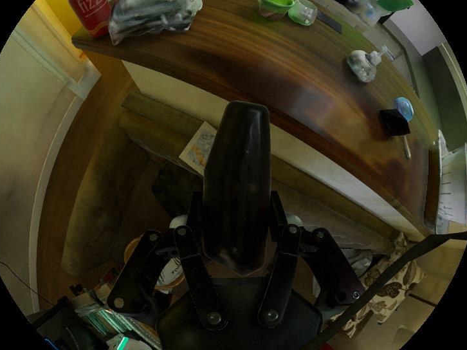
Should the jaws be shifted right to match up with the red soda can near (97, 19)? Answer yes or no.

no

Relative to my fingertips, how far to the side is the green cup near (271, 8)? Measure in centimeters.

right: 8

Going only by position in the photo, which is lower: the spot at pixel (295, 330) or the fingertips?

the spot at pixel (295, 330)

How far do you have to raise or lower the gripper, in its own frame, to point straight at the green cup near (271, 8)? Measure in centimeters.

up: 23

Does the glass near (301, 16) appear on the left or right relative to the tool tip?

right

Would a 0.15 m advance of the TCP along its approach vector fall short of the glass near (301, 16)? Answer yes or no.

yes

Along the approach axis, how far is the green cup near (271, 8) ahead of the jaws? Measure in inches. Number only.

9

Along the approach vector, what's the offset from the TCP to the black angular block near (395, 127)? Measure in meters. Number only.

0.13

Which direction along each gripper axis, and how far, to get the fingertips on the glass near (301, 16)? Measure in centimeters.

right: 14, then up: 23, then forward: 25

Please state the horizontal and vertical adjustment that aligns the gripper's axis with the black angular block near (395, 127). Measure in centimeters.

right: 34, then up: 5

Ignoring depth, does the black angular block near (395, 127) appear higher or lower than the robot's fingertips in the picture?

higher

